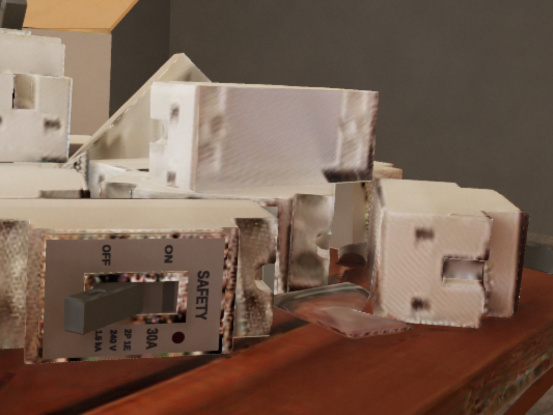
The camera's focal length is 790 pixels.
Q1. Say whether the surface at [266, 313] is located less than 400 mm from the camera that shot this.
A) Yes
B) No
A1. A) Yes

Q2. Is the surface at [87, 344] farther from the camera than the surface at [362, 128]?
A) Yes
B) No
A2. B) No

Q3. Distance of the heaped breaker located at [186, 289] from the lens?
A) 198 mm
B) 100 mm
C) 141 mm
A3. A) 198 mm

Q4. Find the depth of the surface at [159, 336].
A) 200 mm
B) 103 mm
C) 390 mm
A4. A) 200 mm

